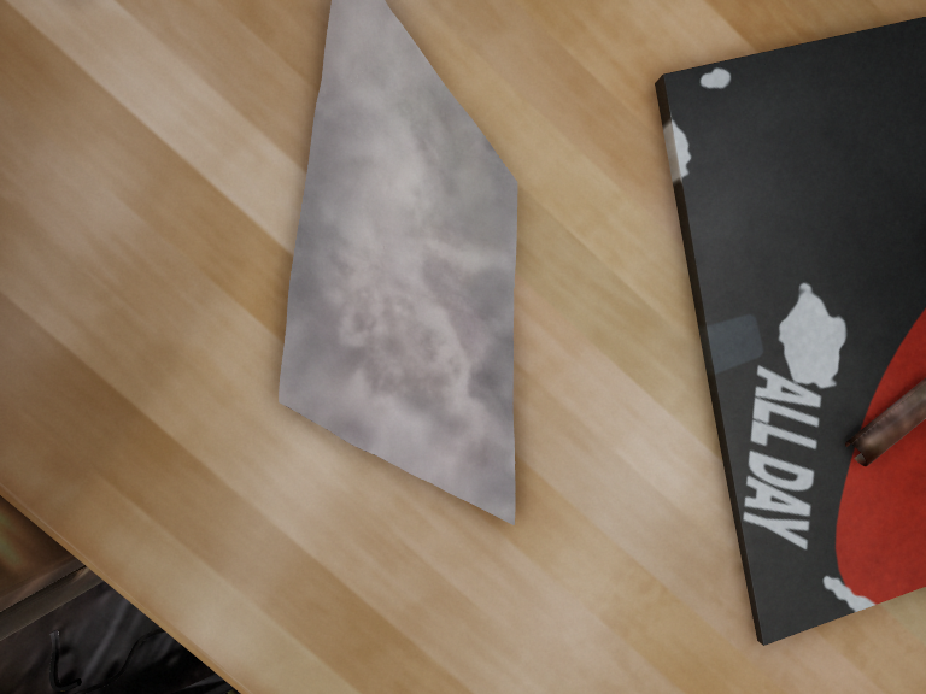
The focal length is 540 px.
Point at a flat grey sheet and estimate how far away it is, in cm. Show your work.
Location: (414, 315)
Endpoints: (396, 466), (400, 23)
Span in pixels = sqrt((400 - 396)**2 + (466 - 23)**2) = 443 px
Physical span ~ 16.0 cm
Depth = focal length * physical span / span in pixels = 540 * 16.0 / 443 = 19.5 cm
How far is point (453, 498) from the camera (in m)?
0.204
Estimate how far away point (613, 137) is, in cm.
21.1
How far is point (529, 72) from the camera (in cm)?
20.8
